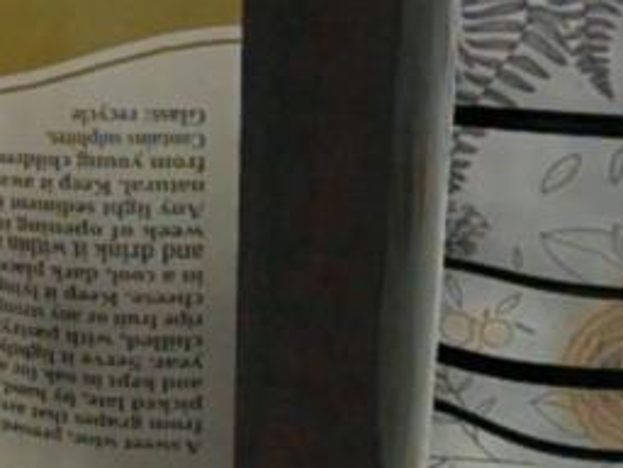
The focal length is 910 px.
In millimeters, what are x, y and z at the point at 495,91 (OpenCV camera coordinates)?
(47, -38, 264)

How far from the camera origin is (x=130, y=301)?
9.8cm

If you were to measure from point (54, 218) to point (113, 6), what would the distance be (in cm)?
2.3

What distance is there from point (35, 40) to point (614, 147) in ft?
0.631

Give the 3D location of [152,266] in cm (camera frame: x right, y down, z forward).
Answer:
(-1.7, 0.3, 9.7)

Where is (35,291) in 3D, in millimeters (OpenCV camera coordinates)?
(-31, 6, 99)

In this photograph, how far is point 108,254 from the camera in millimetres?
97

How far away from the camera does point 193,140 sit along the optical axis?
0.314 ft

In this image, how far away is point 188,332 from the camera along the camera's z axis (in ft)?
0.325

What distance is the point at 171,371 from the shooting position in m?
0.099

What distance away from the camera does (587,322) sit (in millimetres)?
262

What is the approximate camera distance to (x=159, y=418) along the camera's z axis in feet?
0.329

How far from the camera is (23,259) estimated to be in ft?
0.324

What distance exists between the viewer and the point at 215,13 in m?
0.094

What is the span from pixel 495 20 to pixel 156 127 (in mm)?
185
